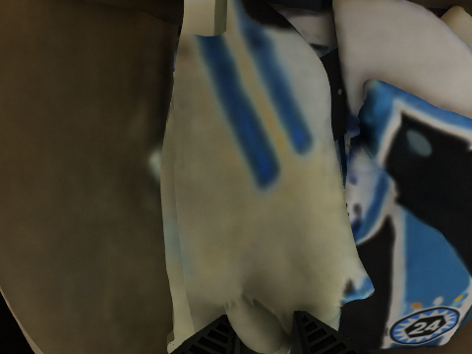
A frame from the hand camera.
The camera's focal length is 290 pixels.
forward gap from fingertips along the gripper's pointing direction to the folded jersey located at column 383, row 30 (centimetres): 9.0
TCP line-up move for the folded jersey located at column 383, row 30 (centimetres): right 8.1, up 13.9
